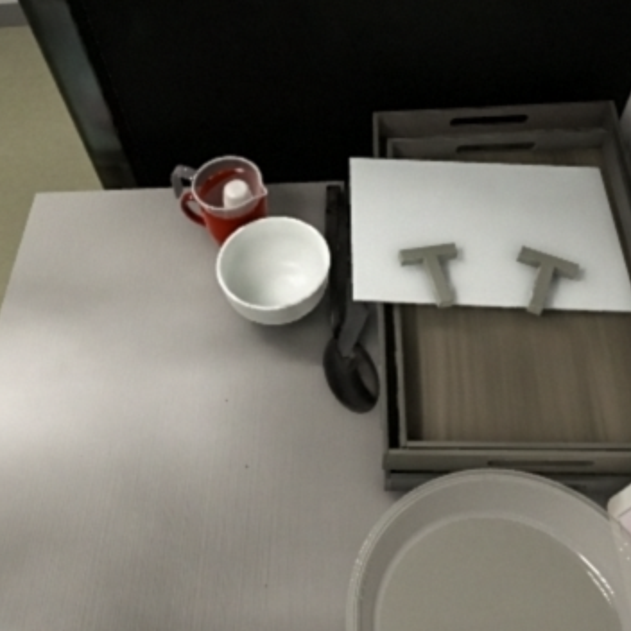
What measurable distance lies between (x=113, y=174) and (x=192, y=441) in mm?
478

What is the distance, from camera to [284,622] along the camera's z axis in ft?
2.131

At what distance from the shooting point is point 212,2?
0.790 metres

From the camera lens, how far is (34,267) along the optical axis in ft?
2.938

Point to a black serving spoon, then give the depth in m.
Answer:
[364,384], 0.763 m

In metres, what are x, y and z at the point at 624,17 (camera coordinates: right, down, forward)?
(0.346, -0.335, 0.805)

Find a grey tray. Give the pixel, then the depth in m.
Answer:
(560, 459), 0.643 m

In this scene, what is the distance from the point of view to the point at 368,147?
97.9 cm

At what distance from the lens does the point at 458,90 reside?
0.894 m

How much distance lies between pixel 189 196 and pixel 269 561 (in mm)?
441

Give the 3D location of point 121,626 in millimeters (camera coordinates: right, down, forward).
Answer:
(-189, 301, 655)

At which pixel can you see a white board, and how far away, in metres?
(549, 214), 0.809 metres

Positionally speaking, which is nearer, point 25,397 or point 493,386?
point 493,386

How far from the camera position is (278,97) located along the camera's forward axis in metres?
0.905

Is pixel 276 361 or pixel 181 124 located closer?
pixel 276 361

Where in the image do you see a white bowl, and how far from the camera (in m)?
(289, 284), 0.846 m

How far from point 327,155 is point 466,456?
515mm

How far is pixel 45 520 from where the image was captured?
0.714 meters

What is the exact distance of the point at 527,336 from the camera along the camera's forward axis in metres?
0.740

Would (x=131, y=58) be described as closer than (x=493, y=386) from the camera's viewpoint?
No

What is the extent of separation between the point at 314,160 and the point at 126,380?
424 mm
